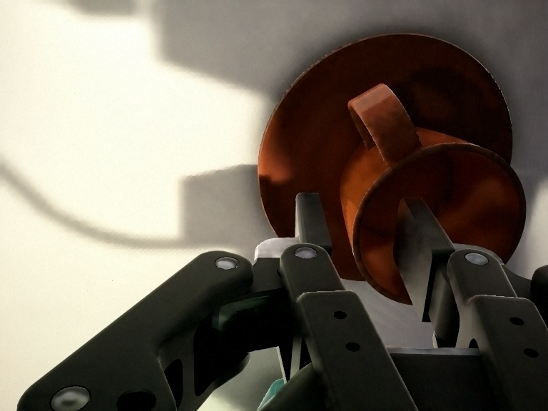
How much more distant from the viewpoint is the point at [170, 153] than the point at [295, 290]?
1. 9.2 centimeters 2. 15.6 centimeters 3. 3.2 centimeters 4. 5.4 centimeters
1. 9.2 centimeters
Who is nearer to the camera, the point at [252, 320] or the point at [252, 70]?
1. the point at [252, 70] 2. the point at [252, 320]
2. the point at [252, 320]
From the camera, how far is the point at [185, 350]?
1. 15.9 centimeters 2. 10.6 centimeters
2. 10.6 centimeters
